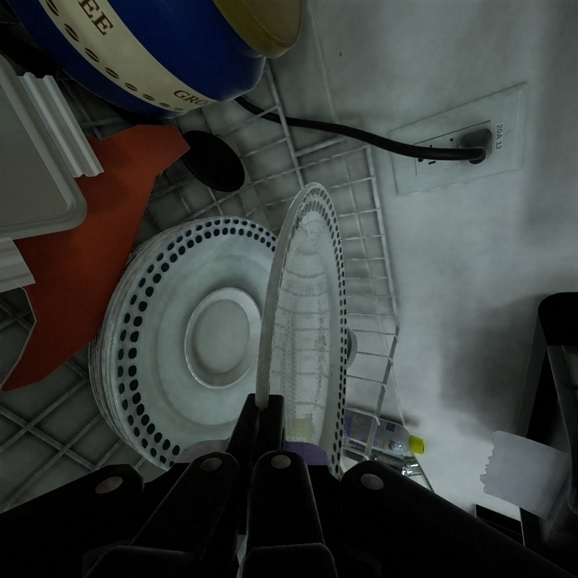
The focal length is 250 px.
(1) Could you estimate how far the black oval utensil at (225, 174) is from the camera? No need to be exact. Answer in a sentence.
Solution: Looking through the camera, the black oval utensil at (225, 174) is about 13 inches away.
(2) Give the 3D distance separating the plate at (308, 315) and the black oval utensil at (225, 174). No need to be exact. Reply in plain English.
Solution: Straight-line distance, the plate at (308, 315) to the black oval utensil at (225, 174): 9 inches.
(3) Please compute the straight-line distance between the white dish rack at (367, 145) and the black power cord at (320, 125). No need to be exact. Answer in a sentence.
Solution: The direct distance between the white dish rack at (367, 145) and the black power cord at (320, 125) works out to 2 inches.
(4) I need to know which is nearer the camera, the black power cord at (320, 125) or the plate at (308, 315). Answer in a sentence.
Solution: Of the black power cord at (320, 125) and the plate at (308, 315), the lower depth value goes to the plate.
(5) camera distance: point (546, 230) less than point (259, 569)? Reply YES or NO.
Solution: NO
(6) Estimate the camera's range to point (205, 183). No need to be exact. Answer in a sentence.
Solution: Along the camera's viewing axis, point (205, 183) is 11 inches out.
